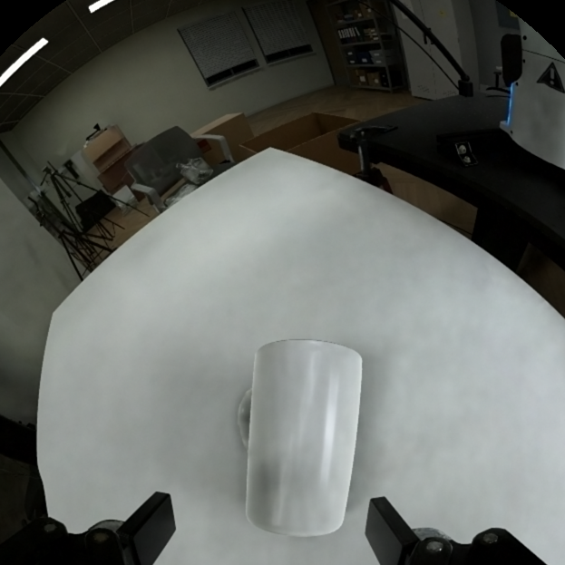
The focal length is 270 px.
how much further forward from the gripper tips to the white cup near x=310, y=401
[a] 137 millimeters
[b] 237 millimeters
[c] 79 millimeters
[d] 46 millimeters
[d] 46 millimeters
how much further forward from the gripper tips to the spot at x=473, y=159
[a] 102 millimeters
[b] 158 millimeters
[a] 102 millimeters
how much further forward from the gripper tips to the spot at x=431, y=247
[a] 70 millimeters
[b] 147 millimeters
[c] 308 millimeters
[b] 147 millimeters
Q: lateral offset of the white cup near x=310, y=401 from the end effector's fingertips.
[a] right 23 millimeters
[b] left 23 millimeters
[a] right 23 millimeters
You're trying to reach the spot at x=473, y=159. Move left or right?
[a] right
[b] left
[a] right
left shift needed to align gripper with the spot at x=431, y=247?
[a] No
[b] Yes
[a] No
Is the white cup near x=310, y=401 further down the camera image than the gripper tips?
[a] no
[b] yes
[a] no
